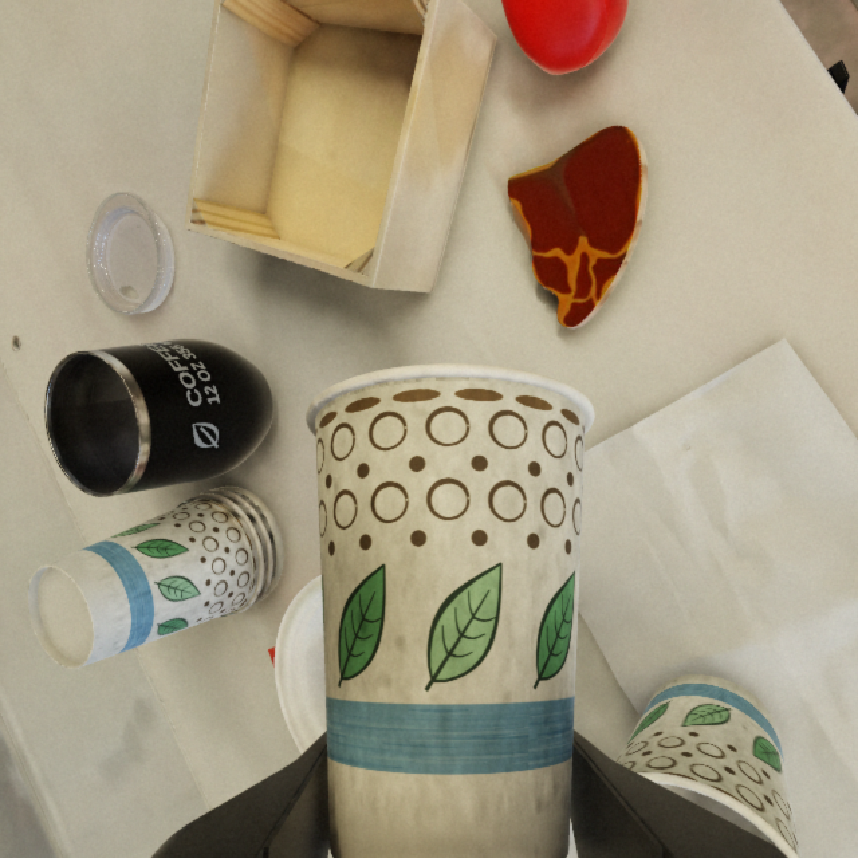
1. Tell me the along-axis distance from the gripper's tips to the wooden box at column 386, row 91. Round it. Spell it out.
Fourteen centimetres
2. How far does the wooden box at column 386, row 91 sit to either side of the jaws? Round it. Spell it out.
Three centimetres left
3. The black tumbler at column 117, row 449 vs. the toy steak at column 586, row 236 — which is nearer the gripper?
The toy steak
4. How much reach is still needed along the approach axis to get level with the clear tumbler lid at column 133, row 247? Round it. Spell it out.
Twenty-five centimetres
